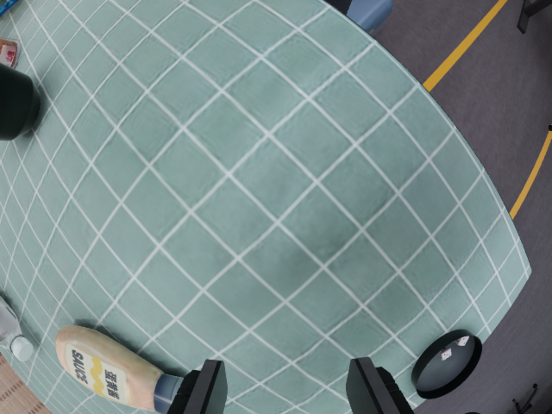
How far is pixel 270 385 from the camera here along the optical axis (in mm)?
188

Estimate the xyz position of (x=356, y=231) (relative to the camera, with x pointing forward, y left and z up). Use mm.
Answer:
(175, -58, -18)

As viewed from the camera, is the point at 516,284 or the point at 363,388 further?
the point at 516,284

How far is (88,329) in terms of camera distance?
170 millimetres

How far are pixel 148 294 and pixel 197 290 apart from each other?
45 millimetres

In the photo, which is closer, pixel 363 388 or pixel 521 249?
pixel 363 388

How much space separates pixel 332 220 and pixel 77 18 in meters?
0.337

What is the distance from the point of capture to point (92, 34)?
16.1 centimetres

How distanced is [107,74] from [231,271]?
20.0 centimetres

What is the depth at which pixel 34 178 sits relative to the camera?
174 mm

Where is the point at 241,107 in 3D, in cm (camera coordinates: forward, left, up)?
(16.8, 2.5, 7.1)

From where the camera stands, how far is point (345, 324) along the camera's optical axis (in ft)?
0.595

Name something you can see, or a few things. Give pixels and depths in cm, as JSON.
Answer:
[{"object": "beige sauce bottle", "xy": [87, 354], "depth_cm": 15.0}, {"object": "black round dice tray", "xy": [443, 379], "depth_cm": 18.4}]

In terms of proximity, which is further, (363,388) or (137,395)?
(137,395)

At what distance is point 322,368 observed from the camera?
7.29 inches

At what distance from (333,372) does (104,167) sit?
26.2 cm

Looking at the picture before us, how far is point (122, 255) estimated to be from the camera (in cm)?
17.8

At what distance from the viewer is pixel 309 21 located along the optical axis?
161mm
